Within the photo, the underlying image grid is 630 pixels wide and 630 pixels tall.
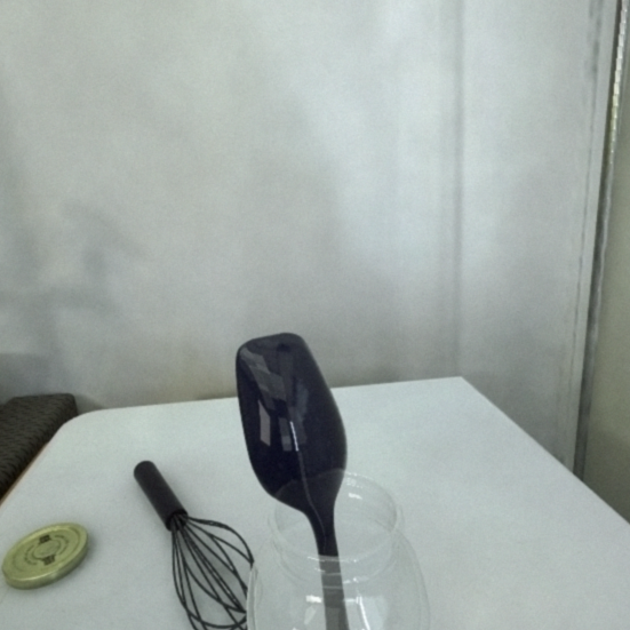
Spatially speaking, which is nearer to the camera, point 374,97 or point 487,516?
point 487,516

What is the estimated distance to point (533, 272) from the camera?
0.941m

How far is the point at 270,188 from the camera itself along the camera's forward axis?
2.712 ft

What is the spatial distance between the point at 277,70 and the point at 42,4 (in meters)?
0.368

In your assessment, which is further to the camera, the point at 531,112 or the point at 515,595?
the point at 531,112

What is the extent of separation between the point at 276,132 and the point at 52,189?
0.392 metres

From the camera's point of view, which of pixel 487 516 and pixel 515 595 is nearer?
pixel 515 595

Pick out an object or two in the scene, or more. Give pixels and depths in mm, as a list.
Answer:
- dark blue spoon (282, 389): 217 mm
- gold jar lid (33, 563): 394 mm
- whisk (164, 505): 428 mm

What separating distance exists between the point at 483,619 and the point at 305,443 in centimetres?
24.5

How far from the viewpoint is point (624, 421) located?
927mm

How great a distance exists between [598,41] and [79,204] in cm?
98.0

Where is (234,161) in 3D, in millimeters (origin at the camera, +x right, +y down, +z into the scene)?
(-141, -270, 807)

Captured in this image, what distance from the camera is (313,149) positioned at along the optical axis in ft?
2.685

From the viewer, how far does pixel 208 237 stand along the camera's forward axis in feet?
2.741

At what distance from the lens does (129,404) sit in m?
0.901

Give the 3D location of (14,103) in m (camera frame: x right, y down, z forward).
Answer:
(-0.483, -0.340, 0.739)

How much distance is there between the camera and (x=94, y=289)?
834mm

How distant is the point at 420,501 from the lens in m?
0.467
